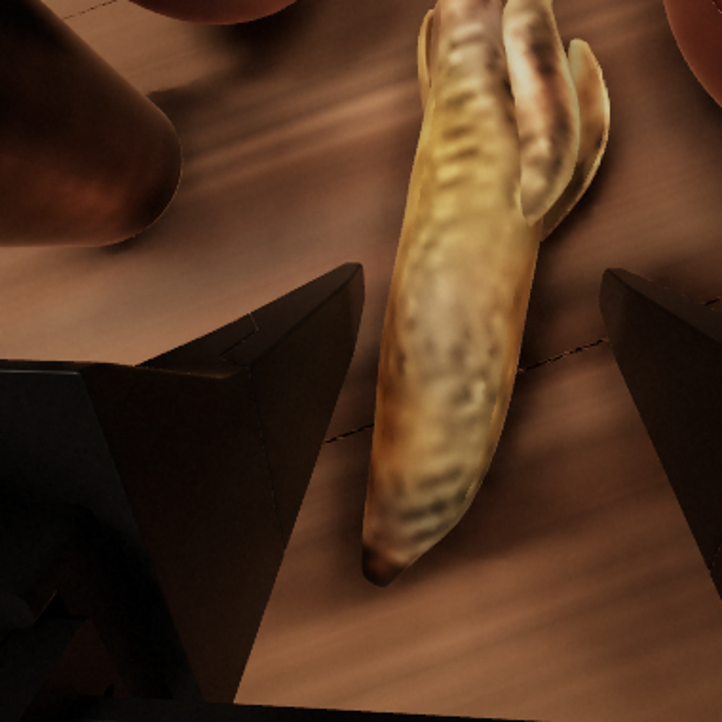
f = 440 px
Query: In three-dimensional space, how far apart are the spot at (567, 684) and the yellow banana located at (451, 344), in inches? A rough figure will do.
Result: 4
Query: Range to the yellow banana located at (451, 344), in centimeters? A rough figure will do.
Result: 9
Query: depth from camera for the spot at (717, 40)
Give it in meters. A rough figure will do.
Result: 0.06
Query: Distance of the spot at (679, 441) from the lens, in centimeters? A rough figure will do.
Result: 7
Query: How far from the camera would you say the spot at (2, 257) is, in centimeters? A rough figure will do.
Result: 15
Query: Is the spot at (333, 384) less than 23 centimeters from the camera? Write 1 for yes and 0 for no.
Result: 1
